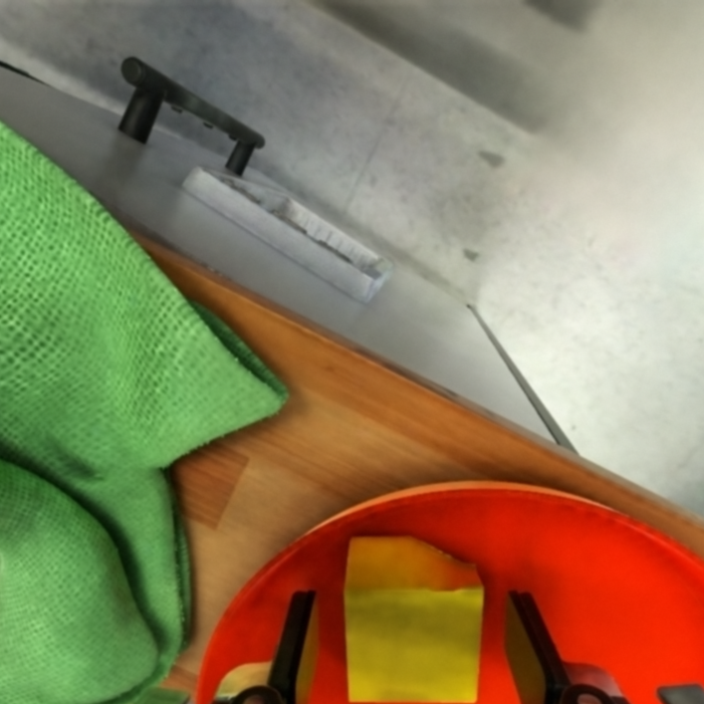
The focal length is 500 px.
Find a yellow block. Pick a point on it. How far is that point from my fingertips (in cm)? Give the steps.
Where the fingertips would meet: pixel (411, 606), depth ≈ 15.8 cm
Yellow block: pixel (417, 612), depth ≈ 14.5 cm
Forward = object depth − fingertip depth = 14.5 − 15.8 = -1.3 cm
Right of the fingertips ≈ 0.1 cm
Down from the fingertips ≈ -0.4 cm
Distance = √(forward² + right² + down²) = √((-1.3)² + 0.1² + (-0.4)²) = 1.4 cm
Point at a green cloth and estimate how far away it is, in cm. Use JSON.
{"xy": [23, 346], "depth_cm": 12.8}
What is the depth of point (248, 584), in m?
0.15
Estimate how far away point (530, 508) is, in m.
0.15
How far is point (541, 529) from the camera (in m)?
0.16
